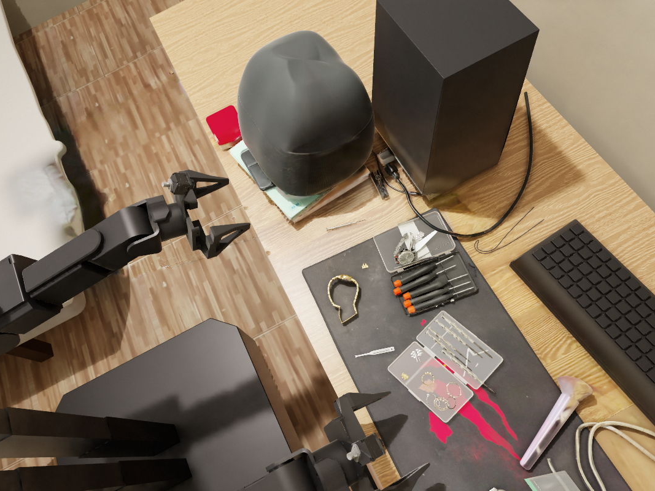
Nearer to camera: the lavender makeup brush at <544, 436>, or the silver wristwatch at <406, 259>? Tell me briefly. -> The lavender makeup brush is closer.
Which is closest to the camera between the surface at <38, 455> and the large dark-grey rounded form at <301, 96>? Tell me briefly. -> It looks like the large dark-grey rounded form at <301, 96> is nearer.
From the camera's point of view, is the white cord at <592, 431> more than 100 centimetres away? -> nope
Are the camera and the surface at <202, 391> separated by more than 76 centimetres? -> yep
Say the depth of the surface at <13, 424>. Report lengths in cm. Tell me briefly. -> The surface at <13, 424> sits about 71.3 centimetres away.
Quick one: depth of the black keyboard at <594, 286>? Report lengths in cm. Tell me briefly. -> About 77.5 centimetres from the camera.
